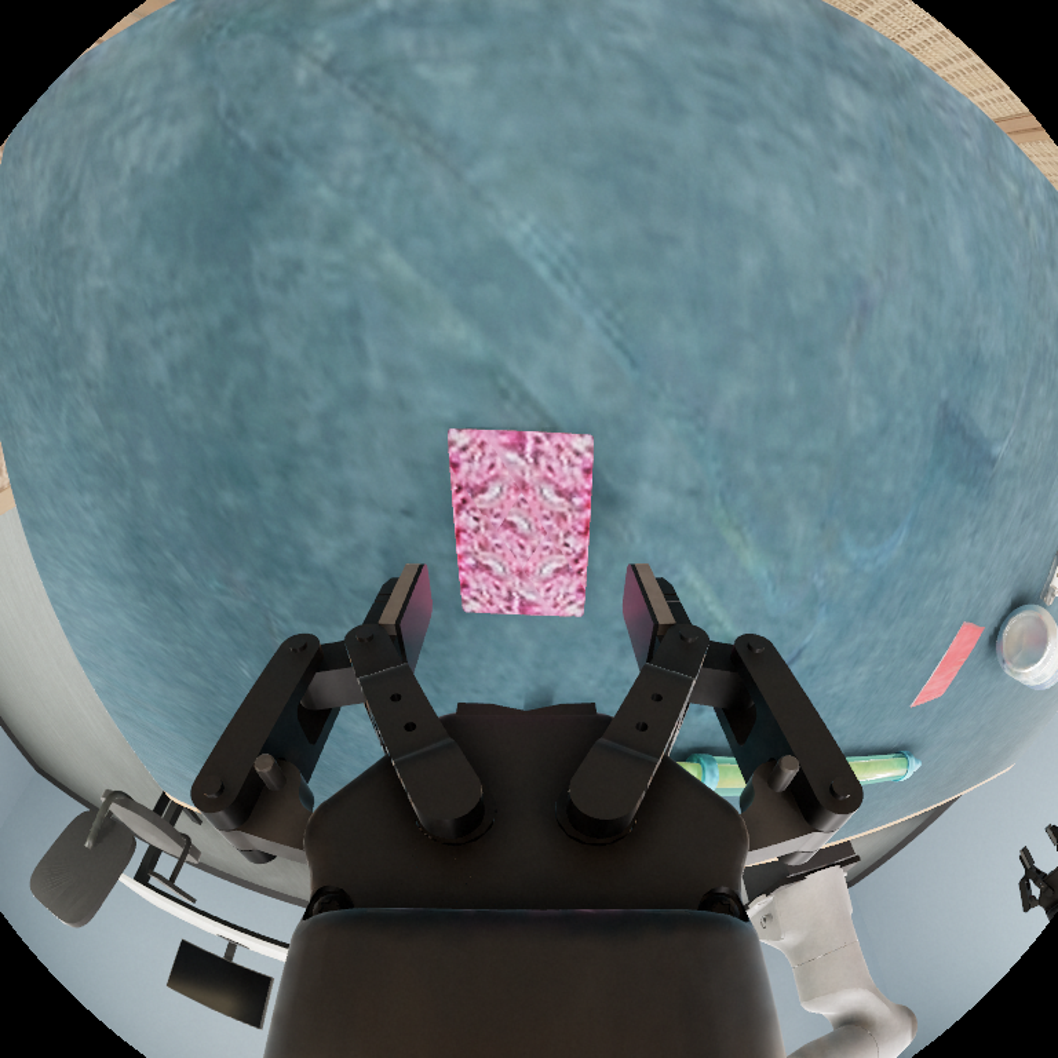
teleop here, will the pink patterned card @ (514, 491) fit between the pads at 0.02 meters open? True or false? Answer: false
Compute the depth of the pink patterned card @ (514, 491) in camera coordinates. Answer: 181 millimeters
